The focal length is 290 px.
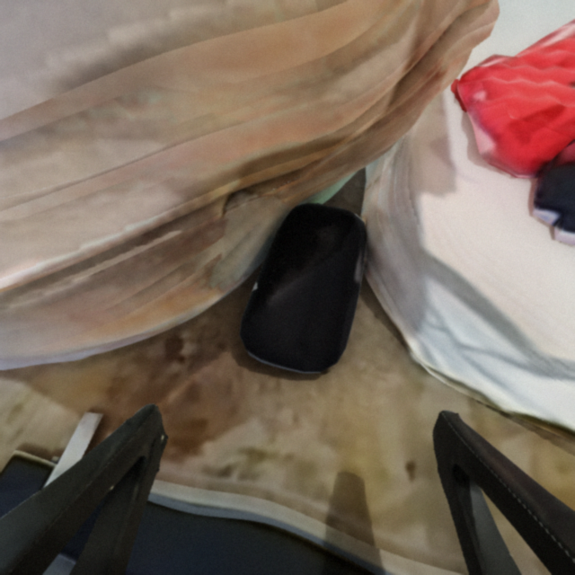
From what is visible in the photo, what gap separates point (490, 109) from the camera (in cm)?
16.7

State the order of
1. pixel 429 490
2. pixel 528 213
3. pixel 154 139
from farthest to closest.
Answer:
1. pixel 528 213
2. pixel 429 490
3. pixel 154 139

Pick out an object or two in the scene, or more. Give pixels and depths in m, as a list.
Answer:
- black case (304,292): 0.159 m

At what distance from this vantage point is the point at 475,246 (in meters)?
0.14

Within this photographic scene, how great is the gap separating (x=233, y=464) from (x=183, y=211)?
4.73 inches

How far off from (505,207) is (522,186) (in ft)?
0.07

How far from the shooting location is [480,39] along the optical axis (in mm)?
103

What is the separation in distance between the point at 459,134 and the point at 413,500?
8.00 inches

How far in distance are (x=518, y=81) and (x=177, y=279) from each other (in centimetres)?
23.0

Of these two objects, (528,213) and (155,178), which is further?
(528,213)

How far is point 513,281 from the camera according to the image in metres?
0.13

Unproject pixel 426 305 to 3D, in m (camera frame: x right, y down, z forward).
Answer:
(0.072, 0.010, 0.149)

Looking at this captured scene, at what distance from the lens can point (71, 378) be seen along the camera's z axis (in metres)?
0.17

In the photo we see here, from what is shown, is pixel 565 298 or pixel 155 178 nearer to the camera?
pixel 155 178

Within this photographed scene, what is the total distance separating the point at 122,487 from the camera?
0.08 m

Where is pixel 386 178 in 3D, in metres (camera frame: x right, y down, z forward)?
(0.063, -0.069, 0.181)

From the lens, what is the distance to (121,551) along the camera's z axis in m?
0.07

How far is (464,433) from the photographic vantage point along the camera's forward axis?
8.0 cm
